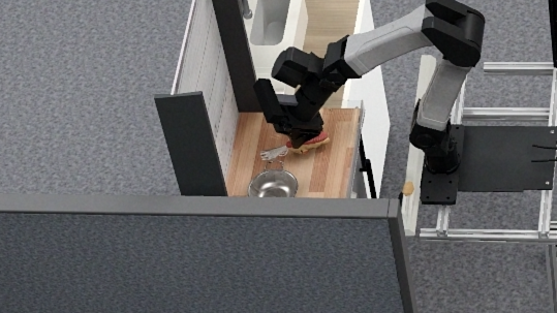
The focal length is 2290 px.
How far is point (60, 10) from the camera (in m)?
5.826
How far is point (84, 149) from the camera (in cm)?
550.7
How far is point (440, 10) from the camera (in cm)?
416.8
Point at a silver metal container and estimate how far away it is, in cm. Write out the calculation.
Pixel: (264, 187)
Endpoints: (253, 178), (295, 178)
Size in pixels = 295 - 253 = 42 px
Real size ≈ 8.4 cm
Distance = focal length * real size / size in pixels = 2290 * 8.4 / 42 = 458.0 cm
